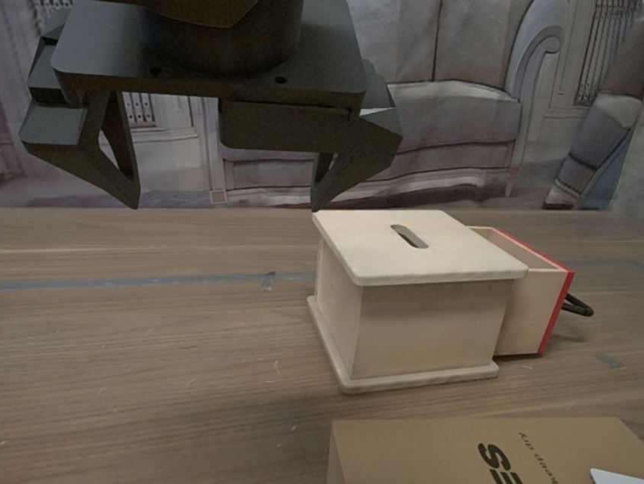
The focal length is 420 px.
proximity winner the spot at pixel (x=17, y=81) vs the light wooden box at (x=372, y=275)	light wooden box at (x=372, y=275)
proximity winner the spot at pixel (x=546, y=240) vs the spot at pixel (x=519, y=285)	spot at pixel (x=519, y=285)
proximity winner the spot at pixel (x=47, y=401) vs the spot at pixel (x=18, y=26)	spot at pixel (x=47, y=401)
